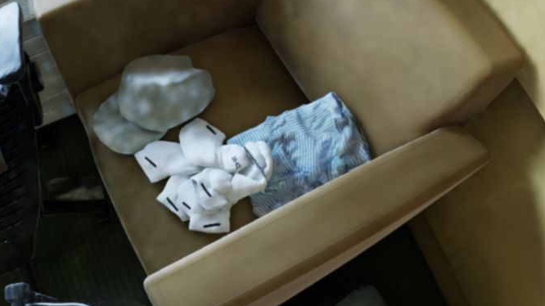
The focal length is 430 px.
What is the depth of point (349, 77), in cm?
84.3
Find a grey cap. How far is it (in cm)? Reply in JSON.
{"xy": [153, 85], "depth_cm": 83.2}
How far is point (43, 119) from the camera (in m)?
1.154
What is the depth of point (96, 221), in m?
1.284
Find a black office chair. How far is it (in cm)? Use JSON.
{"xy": [21, 185], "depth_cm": 83.0}
